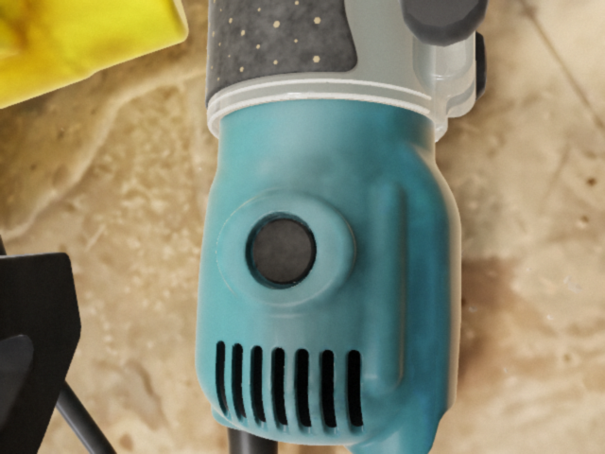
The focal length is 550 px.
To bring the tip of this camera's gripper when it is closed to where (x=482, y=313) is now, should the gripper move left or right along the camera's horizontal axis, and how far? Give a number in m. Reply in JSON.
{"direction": "right", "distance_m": 0.048}

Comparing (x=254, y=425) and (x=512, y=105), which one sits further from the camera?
(x=512, y=105)

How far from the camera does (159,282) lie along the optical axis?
0.215 metres

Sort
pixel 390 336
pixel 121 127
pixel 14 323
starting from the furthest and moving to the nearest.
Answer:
1. pixel 121 127
2. pixel 390 336
3. pixel 14 323

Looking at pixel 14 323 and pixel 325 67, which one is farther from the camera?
pixel 325 67

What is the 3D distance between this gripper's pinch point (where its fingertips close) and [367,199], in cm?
4.3

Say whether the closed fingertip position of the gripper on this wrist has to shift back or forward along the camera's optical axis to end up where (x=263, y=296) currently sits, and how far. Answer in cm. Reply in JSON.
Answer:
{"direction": "forward", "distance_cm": 3.8}

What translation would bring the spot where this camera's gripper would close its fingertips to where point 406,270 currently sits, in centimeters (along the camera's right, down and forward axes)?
(1.5, 0.1, 4.2)

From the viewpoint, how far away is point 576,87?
0.578 ft

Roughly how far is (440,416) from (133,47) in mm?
149

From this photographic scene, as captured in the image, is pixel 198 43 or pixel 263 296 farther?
pixel 198 43

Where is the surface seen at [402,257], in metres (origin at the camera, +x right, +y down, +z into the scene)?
(0.023, 0.007, 0.125)

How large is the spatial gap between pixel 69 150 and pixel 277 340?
0.524ft

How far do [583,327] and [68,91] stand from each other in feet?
0.727

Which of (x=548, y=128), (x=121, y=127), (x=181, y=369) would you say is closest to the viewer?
(x=548, y=128)

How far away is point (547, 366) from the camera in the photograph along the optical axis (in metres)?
0.168

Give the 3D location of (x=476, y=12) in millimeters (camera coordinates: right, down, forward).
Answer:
(39, -48, 124)

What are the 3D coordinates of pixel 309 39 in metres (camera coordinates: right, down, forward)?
(0.002, -0.043, 0.126)

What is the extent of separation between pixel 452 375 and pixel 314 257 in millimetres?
46

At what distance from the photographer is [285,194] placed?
125 mm

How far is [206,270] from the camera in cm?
14.0

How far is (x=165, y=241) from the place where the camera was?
216 mm

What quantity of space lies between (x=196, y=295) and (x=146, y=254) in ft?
0.092

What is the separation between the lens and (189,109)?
0.723 feet

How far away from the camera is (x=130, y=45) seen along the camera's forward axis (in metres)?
0.183

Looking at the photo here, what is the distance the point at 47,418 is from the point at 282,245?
0.062 m

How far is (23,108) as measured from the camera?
248 mm
